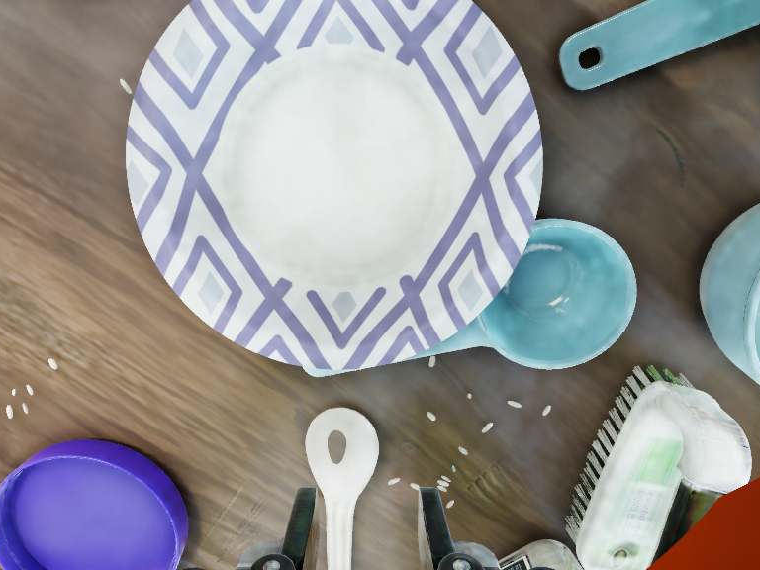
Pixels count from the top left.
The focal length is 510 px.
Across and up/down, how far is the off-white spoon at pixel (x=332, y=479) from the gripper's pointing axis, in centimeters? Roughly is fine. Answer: Go 2 centimeters left and 3 centimeters down.
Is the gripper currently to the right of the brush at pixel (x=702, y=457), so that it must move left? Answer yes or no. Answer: No
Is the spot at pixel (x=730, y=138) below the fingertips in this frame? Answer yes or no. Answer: No.
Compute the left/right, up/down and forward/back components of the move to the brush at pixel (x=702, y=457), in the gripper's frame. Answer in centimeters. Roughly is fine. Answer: You'd move 13 centimeters right, 1 centimeter up and 2 centimeters forward.
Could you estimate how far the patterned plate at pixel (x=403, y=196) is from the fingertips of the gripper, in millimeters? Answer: roughly 127 millimeters
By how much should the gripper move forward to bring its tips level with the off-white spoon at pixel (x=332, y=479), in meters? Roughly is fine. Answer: Approx. 0.08 meters.
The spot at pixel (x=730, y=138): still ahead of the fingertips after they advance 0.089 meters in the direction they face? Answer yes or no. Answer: No
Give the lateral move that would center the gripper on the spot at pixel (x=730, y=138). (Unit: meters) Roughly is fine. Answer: About 0.15 meters right.
